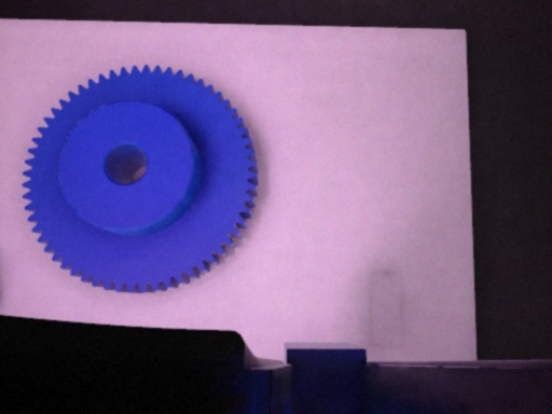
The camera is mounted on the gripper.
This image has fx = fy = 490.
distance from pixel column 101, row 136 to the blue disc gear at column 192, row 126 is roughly 2.4 cm
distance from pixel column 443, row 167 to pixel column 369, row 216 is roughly 2.5 cm
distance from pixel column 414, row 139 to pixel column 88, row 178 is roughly 8.9 cm
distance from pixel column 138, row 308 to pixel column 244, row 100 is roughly 6.6 cm
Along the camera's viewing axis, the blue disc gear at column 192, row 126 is 13.2 cm out.
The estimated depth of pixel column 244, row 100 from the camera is 14.4 cm.
